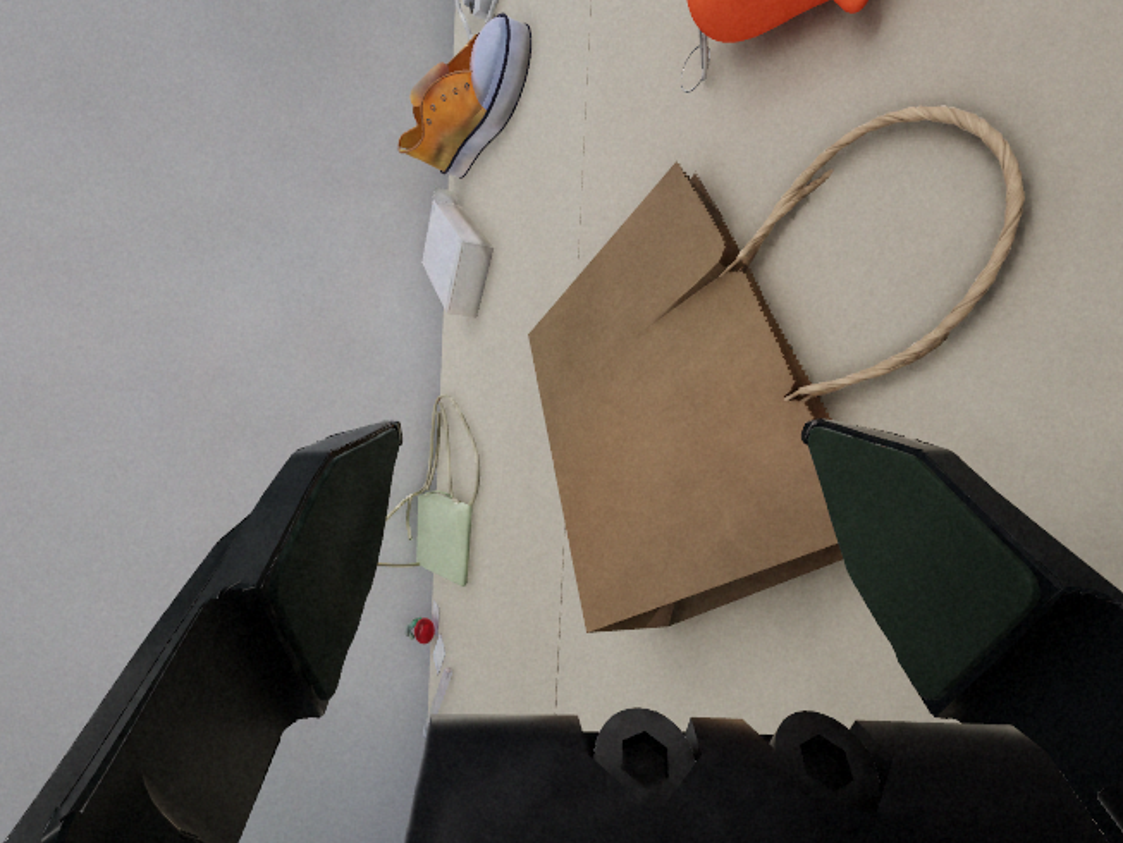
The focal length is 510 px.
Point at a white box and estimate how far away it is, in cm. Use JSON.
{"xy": [461, 252], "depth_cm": 57.0}
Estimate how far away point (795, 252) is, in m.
0.24
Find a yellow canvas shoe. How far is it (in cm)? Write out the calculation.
Pixel: (446, 98)
Endpoints: (435, 65), (507, 124)
Size in pixels = √((507 - 435)² + (124 - 65)²) = 93 px
Real size ≈ 10.3 cm
Distance from the camera = focal length · real size / size in pixels = 510 · 10.3 / 93 = 56.5 cm
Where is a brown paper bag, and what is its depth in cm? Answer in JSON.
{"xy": [642, 362], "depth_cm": 27.9}
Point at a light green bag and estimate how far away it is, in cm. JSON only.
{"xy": [437, 541], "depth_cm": 68.8}
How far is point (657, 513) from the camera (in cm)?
25.1
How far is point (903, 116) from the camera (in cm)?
18.9
